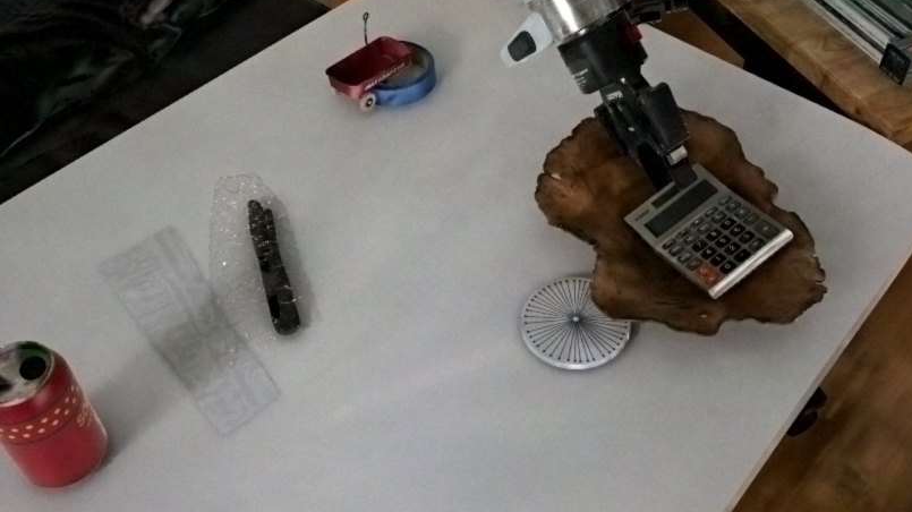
If you measured from the camera, would the black cutlery or the blue tape roll seen at [426, 86] be closer? Reply in plain English.
In the depth comparison of the black cutlery and the blue tape roll seen at [426, 86], the closer one is the black cutlery.

If you measured from the camera, would the white round coaster or the soda can be closer? Reply in plain English.
In the depth comparison of the white round coaster and the soda can, the closer one is the soda can.

If you measured from the camera, would the red toy wagon or the calculator be closer? Reply in plain English.
In the depth comparison of the red toy wagon and the calculator, the closer one is the calculator.

Let me know whether the black cutlery exceeds 1.3 in in width.
Yep

